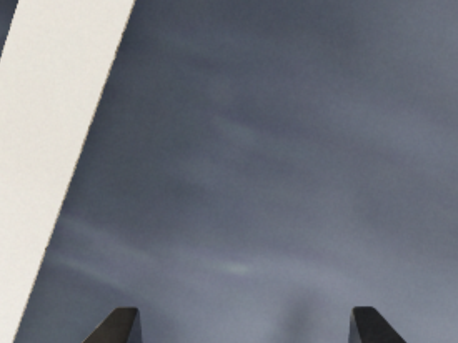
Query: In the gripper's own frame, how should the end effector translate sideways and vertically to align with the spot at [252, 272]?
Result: Right: 1 mm / down: 11 mm
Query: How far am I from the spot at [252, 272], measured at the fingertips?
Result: Around 34 mm
